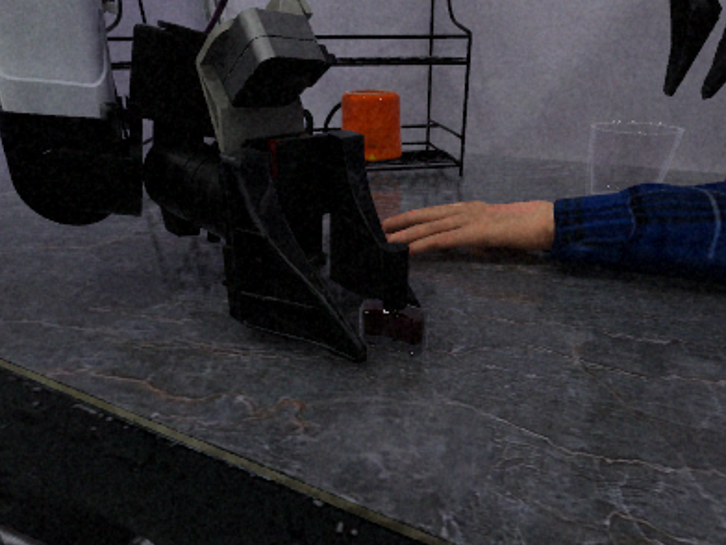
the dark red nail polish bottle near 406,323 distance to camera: 25.6 centimeters.
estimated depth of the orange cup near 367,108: 64.0 centimeters.
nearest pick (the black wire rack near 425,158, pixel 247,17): Pixel 247,17.
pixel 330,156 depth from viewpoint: 29.3 centimeters.
